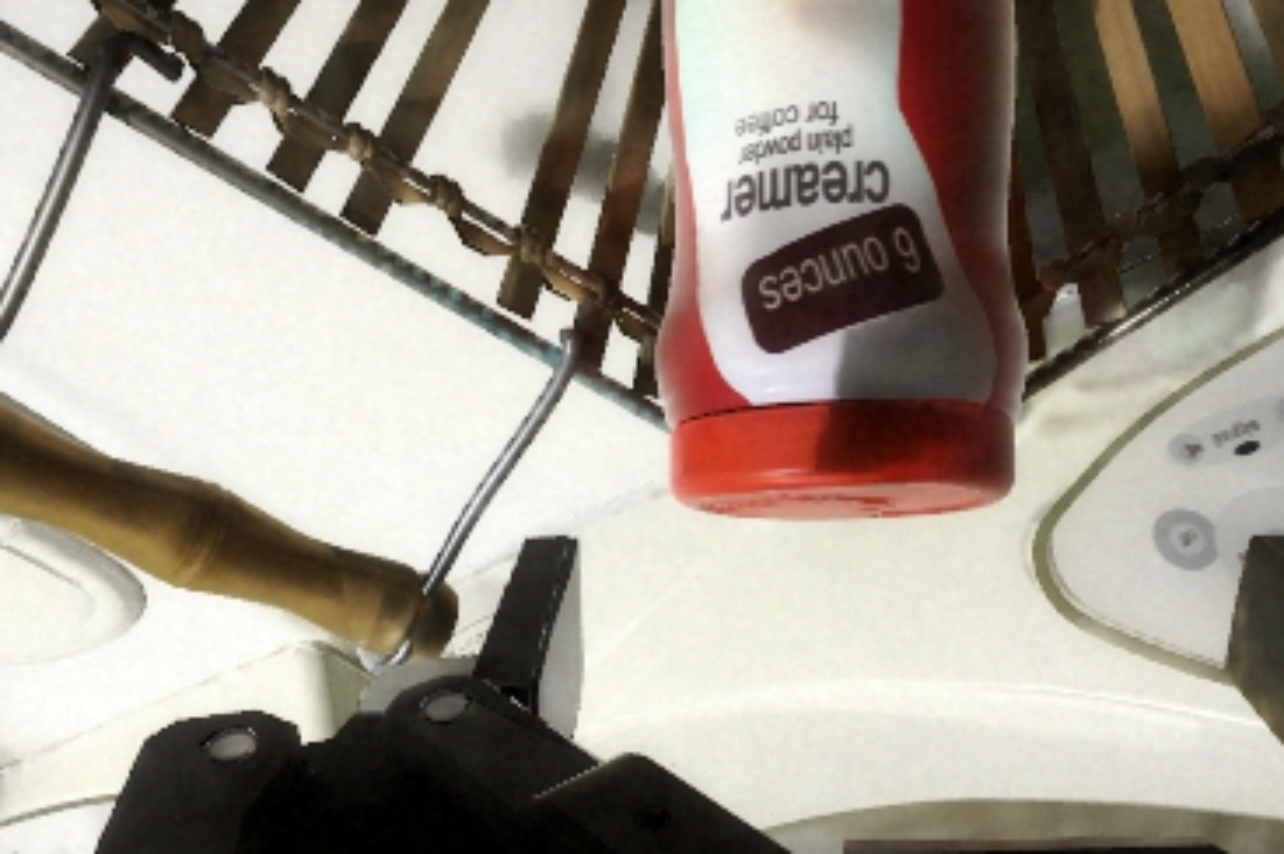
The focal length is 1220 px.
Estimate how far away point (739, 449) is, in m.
0.207
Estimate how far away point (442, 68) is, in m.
0.231
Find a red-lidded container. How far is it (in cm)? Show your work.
Location: (883, 225)
Opposite edges: (668, 107), (1014, 97)
Size in pixels = sqrt((1014 - 668)^2 + (107 - 97)^2) = 346 px
Physical size: about 6.3 cm
Depth = focal length * physical size / size in pixels = 1220 * 6.3 / 346 = 22.2 cm
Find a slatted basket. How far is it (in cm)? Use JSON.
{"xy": [337, 593], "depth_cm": 24.1}
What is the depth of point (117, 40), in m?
0.190
